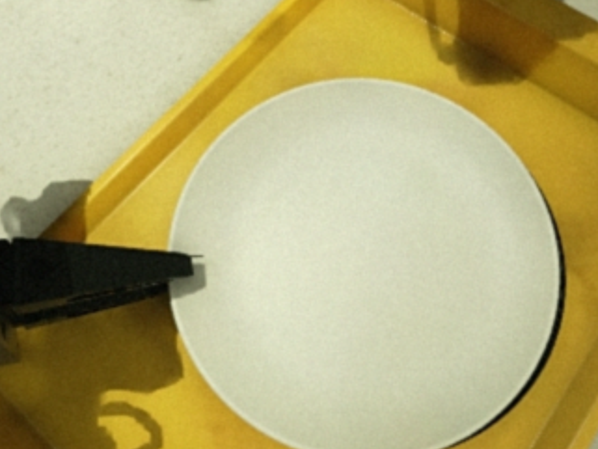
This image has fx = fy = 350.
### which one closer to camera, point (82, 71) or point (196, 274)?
point (196, 274)

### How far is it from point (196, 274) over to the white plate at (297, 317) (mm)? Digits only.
58

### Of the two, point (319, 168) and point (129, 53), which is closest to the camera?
point (319, 168)

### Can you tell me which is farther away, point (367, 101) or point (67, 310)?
point (367, 101)

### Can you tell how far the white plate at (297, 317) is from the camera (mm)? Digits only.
185

